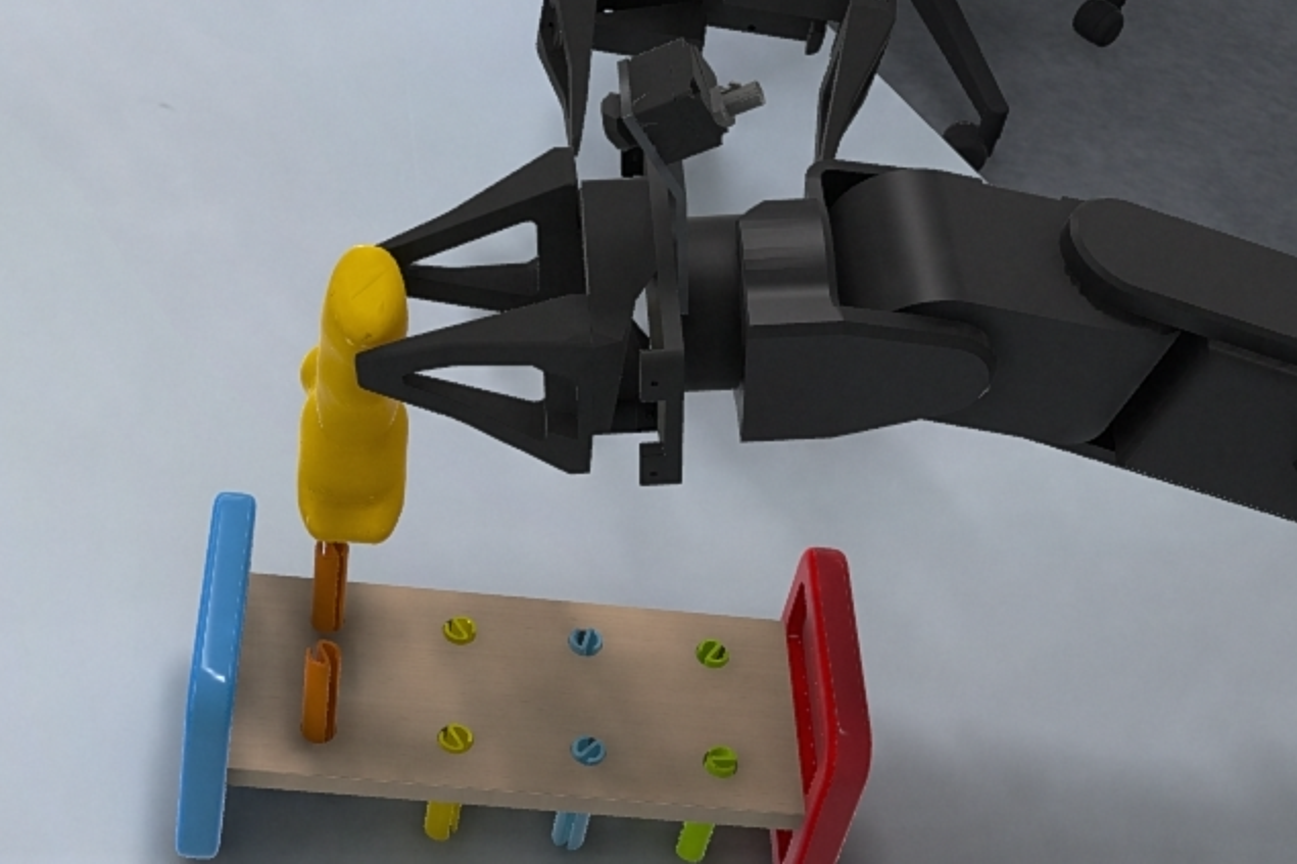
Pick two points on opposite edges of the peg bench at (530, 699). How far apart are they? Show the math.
Actual size ≈ 23.3 cm
Edge pixels: (190, 673), (869, 725)
Apparent size = √((869 − 190)² + (725 − 673)²) = 681 px
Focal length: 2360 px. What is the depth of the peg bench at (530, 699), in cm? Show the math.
Depth = focal length × actual size / apparent size = 2360 × 23.3 / 681 = 80.7 cm
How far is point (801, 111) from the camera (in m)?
1.252
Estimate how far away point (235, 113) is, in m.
1.175
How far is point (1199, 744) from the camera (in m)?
0.958
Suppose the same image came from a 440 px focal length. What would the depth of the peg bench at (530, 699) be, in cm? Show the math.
Depth = focal length × actual size / apparent size = 440 × 23.3 / 681 = 15.1 cm
